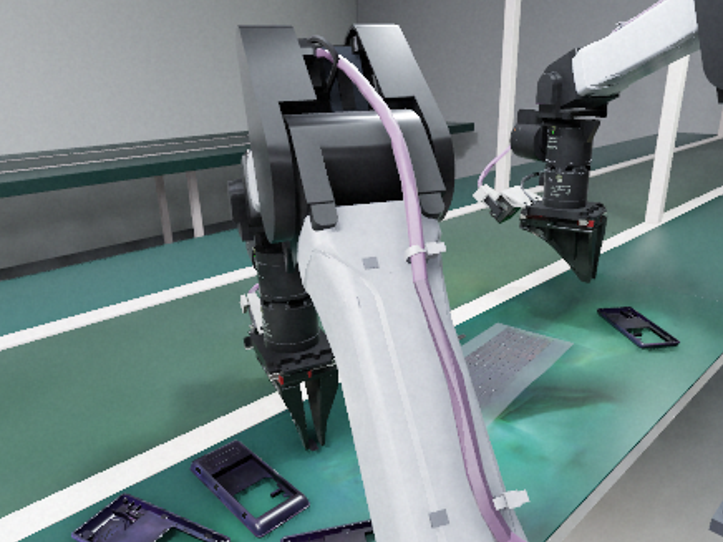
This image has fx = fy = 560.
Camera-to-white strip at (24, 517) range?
Roughly 488 millimeters
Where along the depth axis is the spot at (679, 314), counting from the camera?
Roughly 858 millimeters
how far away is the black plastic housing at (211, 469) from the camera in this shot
Roughly 526 millimeters
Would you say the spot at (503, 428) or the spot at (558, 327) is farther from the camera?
The spot at (558, 327)
